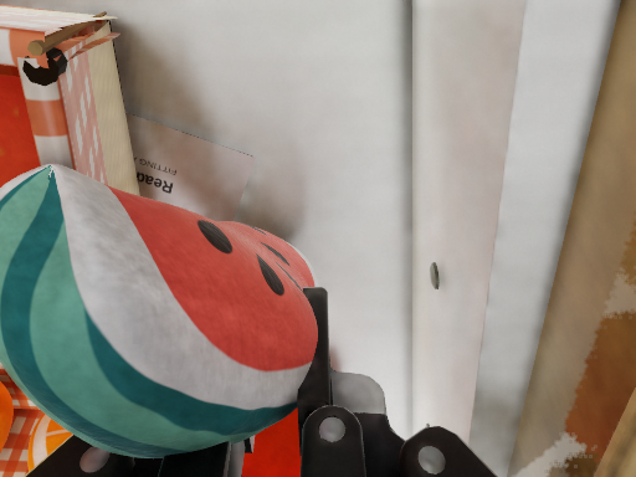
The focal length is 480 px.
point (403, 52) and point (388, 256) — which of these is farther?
point (388, 256)

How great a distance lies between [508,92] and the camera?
7.3 cm

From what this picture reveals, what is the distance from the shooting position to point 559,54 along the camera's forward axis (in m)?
0.07

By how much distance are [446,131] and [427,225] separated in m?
0.05

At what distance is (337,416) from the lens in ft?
0.31

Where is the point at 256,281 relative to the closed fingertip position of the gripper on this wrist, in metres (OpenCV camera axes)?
(-0.002, -0.012, -0.043)

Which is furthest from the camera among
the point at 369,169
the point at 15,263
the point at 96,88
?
the point at 369,169

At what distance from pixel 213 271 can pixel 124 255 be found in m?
0.02

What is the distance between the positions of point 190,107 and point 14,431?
8.40 inches

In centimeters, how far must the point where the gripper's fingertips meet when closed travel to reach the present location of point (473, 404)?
5.6

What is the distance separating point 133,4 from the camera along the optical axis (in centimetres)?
15.0

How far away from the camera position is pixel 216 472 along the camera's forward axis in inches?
3.38

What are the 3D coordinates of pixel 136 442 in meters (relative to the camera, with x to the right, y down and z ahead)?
(-0.029, 0.033, 0.077)

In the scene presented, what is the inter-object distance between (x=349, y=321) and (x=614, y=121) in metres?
0.18

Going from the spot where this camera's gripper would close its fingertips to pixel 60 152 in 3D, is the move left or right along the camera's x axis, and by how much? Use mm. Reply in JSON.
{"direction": "left", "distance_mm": 28}

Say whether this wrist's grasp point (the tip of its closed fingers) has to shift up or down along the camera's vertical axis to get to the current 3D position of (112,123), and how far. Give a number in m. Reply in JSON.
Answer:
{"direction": "up", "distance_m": 0.053}

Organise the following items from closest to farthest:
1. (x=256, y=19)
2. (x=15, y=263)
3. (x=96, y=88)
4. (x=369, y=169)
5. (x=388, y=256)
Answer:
(x=15, y=263) < (x=96, y=88) < (x=256, y=19) < (x=369, y=169) < (x=388, y=256)

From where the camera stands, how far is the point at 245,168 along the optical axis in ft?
0.60

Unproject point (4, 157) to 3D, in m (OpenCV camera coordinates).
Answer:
(-0.079, -0.020, 0.121)

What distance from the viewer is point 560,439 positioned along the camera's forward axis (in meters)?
0.10

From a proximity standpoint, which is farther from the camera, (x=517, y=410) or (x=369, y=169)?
(x=369, y=169)

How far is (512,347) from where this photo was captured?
0.348ft

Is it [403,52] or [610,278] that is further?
[403,52]

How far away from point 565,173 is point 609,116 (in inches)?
0.49

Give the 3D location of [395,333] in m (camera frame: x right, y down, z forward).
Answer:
(0.039, 0.048, 0.242)

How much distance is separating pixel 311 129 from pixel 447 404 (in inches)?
4.16

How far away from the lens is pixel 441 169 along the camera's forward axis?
130 millimetres
